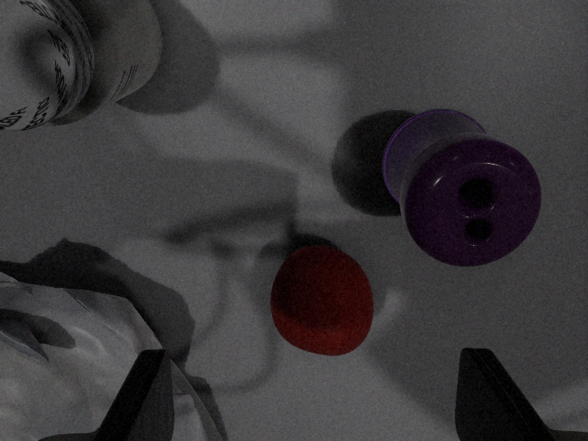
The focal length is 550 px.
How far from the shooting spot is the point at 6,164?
239 mm

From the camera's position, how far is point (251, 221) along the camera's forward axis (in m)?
0.247

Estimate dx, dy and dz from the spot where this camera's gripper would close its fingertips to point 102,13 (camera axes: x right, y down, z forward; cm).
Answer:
(-6.0, -9.6, 2.4)

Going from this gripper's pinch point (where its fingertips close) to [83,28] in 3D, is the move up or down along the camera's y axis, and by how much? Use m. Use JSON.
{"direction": "up", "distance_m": 0.088}

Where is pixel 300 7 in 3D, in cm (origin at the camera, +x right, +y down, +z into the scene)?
(0.3, -8.3, 21.4)

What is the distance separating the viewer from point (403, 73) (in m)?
0.222

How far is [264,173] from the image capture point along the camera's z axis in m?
0.239

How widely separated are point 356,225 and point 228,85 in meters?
0.083

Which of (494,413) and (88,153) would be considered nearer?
(494,413)

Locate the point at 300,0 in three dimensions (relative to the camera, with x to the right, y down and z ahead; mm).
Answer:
(3, -85, 213)

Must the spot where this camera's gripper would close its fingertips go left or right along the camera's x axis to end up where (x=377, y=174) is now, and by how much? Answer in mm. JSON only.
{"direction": "right", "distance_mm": 31}

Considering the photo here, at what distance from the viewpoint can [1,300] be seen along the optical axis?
0.208 m

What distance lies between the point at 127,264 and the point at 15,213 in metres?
0.054

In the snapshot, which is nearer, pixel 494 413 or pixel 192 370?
pixel 494 413

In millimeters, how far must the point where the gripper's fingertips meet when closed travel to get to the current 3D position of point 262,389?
157

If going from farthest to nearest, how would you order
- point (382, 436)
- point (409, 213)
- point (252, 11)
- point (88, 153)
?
point (382, 436) > point (88, 153) > point (252, 11) > point (409, 213)

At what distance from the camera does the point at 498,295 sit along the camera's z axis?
25.9 centimetres

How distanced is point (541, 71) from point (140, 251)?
0.189 meters

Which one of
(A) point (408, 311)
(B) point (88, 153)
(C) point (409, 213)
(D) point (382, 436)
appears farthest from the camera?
(D) point (382, 436)

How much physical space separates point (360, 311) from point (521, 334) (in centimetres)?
9.9

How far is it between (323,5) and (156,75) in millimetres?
73

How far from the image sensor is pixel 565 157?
234mm

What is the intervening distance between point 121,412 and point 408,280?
17.9 cm

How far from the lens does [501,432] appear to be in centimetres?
10.1

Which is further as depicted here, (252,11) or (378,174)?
(378,174)

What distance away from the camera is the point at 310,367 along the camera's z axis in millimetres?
276

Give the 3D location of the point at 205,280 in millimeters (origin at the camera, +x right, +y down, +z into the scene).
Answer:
(-42, 28, 258)
